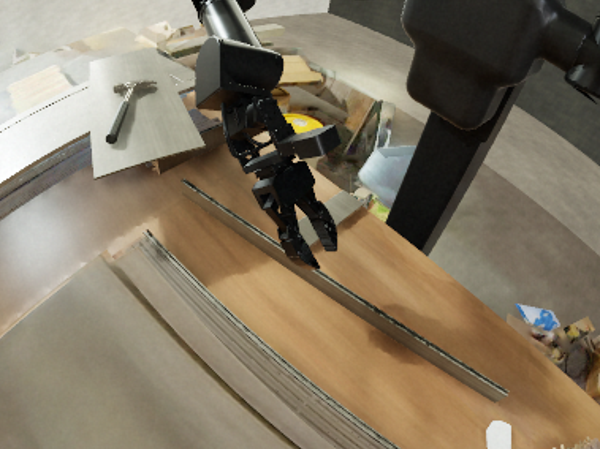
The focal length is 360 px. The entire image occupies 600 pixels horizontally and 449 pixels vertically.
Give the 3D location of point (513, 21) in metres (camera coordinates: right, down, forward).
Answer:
(0.304, -0.317, 0.408)

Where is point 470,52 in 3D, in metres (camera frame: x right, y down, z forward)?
(0.269, -0.290, 0.494)

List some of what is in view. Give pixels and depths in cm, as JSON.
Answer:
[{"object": "flat panel", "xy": [138, 144], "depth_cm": 65.5}, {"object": "long narrow strip", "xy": [258, 242], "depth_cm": 68.4}]

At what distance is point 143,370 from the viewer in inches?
10.92

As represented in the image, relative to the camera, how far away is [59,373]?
260mm

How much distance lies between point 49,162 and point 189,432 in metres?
0.704

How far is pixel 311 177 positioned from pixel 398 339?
31.2 cm

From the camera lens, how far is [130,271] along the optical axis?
0.377 meters

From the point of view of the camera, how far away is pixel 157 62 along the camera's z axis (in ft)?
3.086

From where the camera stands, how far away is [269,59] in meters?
0.504

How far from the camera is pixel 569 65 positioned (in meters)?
0.395

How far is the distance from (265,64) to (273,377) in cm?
46.1

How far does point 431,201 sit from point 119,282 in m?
0.806

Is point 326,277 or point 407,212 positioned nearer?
point 326,277

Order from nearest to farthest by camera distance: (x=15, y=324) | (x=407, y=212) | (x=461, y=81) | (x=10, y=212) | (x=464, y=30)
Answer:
(x=15, y=324)
(x=464, y=30)
(x=461, y=81)
(x=10, y=212)
(x=407, y=212)

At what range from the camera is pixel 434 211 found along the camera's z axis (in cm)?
92.6

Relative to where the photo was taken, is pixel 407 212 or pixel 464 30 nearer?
pixel 464 30

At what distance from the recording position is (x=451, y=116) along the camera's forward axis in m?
0.610
